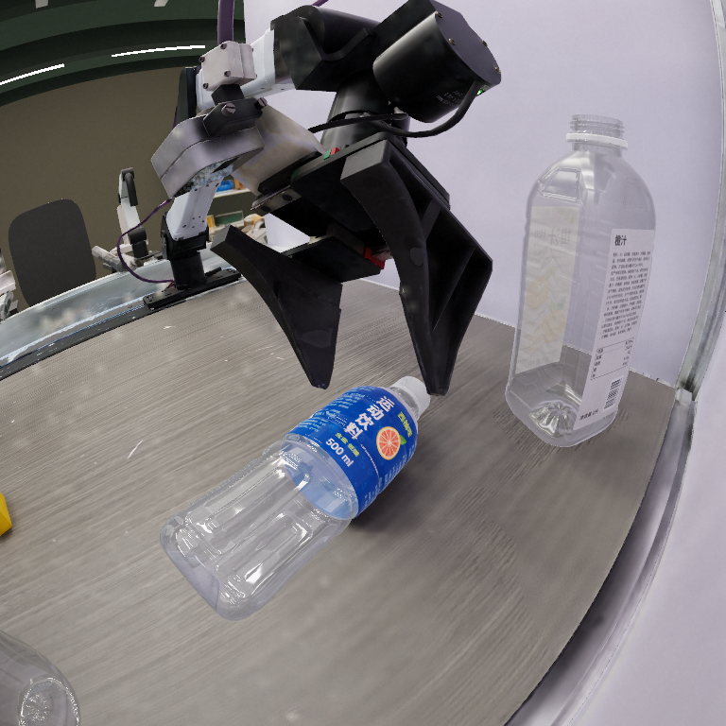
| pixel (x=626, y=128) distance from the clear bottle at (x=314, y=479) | 19.1 inches |
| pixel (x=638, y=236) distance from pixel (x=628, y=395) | 7.4 inches |
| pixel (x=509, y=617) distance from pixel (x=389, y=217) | 7.9 inches |
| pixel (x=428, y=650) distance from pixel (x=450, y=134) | 23.8 inches |
